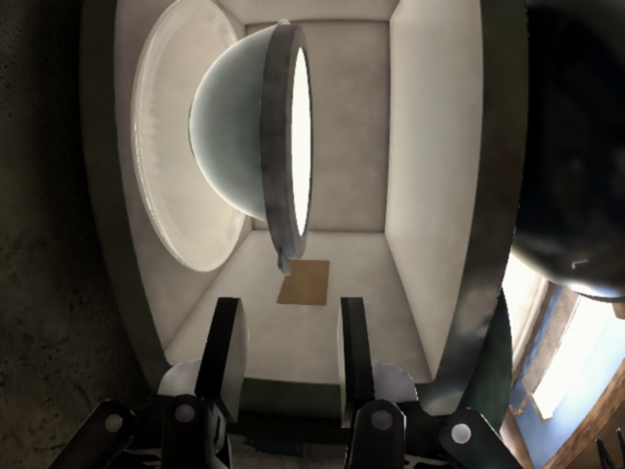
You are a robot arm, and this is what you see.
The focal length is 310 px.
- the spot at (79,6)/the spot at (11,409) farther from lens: spot at (79,6)
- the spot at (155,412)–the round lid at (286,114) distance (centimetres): 14.1
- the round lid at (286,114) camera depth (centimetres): 15.3
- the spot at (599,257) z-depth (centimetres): 13.3
